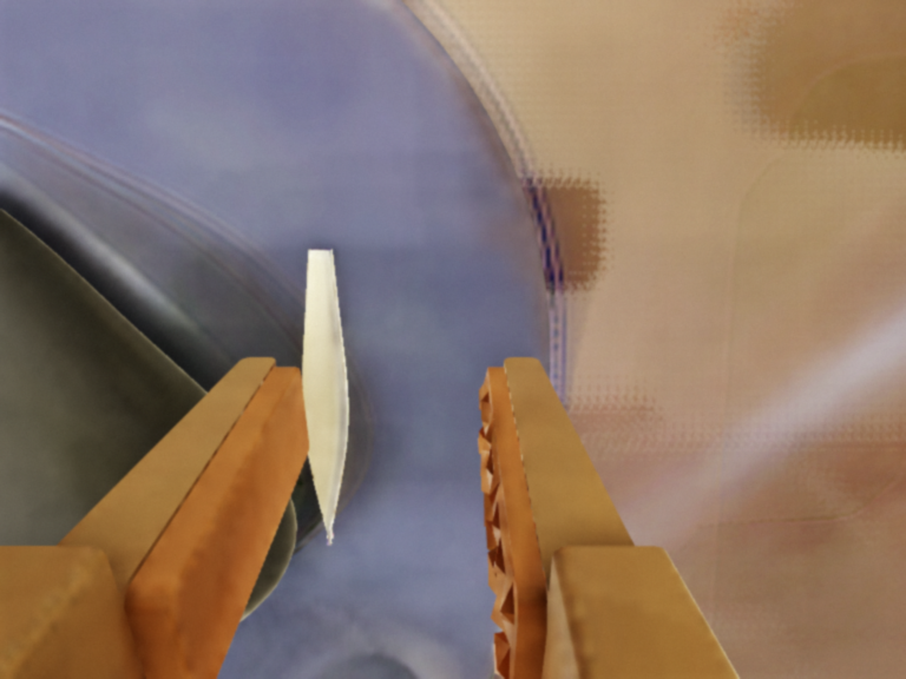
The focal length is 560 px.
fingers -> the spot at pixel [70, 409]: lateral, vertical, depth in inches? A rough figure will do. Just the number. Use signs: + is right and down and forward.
[-2, 0, 1]
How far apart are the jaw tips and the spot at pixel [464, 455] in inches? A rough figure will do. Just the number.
2
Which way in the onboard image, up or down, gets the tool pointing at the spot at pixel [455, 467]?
down
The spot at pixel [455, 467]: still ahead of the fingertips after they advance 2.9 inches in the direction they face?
No
